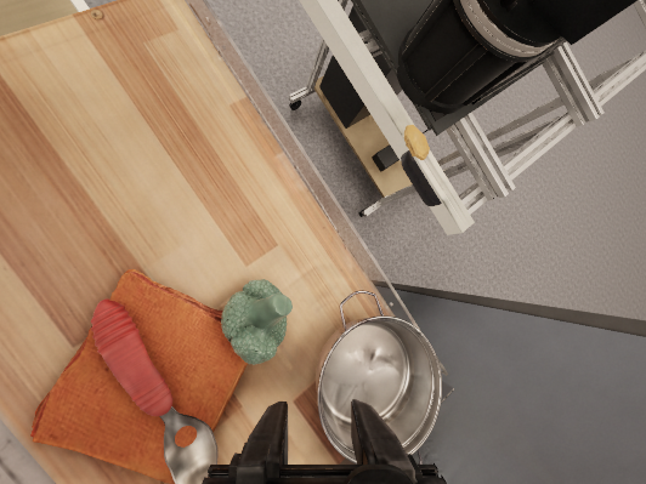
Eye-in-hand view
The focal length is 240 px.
gripper lateral delta to the silver metal pot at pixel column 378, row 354 ... 5 centimeters to the right
gripper lateral delta to the spot at pixel column 215, row 245 ... 8 centimeters to the left
gripper lateral delta to the spot at pixel column 96, row 234 ... 15 centimeters to the left
the silver metal pot forward offset from the gripper tips along the tool axis ... 6 centimeters
the spot at pixel column 233, row 414 from gripper fingertips ... 8 centimeters
the spot at pixel column 215, row 245 distance along gripper axis ... 3 centimeters
